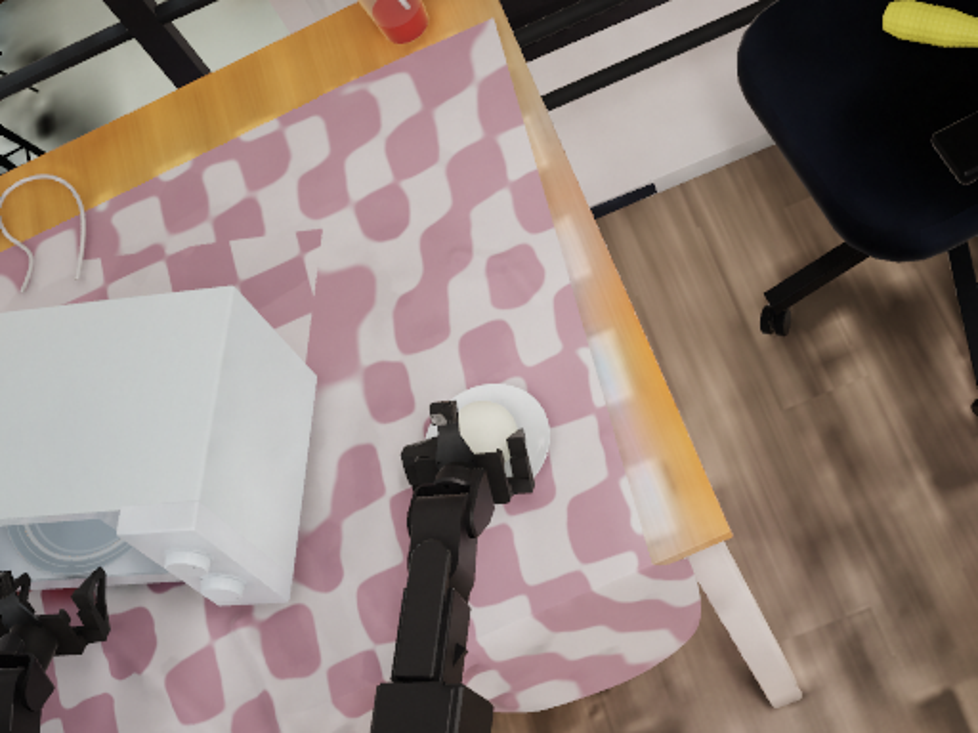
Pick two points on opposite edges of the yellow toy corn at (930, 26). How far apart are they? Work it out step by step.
Physical size ≈ 5.3 cm
Edges: (927, 43), (935, 5)
Size in the image = sqrt((935 - 927)^2 + (43 - 5)^2) = 39 px
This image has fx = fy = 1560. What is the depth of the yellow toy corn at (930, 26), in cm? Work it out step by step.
Distance from the camera = focal length * physical size / size in the image = 1560 * 5.3 / 39 = 212.0 cm
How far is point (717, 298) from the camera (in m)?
2.739
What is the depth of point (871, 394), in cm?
256.3
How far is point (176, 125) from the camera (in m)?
2.282
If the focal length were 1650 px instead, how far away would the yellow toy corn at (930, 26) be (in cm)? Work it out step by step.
Distance from the camera = focal length * physical size / size in the image = 1650 * 5.3 / 39 = 224.2 cm
